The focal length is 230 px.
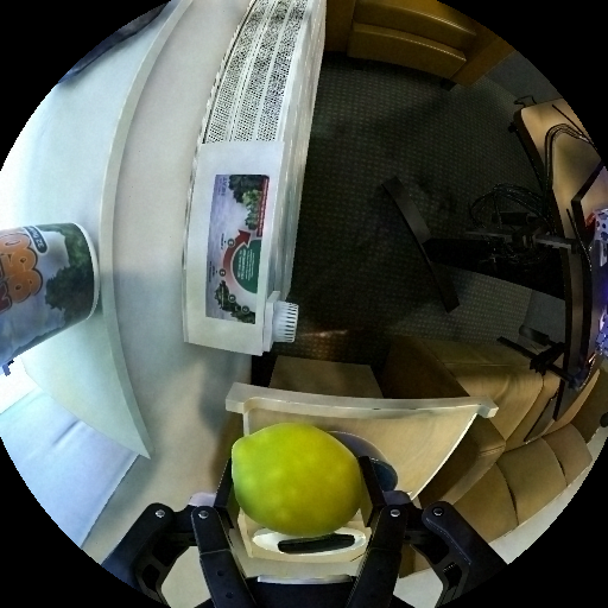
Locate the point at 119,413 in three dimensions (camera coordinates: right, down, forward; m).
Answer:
(-0.200, 0.119, 0.170)

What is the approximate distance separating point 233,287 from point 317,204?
661 mm

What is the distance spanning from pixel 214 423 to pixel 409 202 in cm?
95.7

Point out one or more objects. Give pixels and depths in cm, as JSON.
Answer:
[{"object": "yellow lemon", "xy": [306, 480], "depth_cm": 7.4}, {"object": "black eyeglass case", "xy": [340, 543], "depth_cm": 26.9}, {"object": "thermostat knob", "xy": [280, 322], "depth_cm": 32.4}]

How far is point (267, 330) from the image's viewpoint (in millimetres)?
323

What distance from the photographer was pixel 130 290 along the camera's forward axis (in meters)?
0.191

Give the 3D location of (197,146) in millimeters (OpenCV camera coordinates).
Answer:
(-152, -224, 247)

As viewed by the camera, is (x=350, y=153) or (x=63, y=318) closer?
(x=63, y=318)

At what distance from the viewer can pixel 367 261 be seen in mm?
886

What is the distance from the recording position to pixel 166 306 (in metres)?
0.270

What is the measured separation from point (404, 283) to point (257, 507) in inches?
37.91

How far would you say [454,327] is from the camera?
950 mm

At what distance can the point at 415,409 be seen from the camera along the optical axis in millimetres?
243

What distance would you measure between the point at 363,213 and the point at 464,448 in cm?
84.5

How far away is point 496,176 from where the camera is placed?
2.392 ft

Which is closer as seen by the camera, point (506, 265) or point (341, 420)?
point (341, 420)

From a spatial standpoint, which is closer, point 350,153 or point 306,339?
point 350,153

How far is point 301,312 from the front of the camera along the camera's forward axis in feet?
3.127
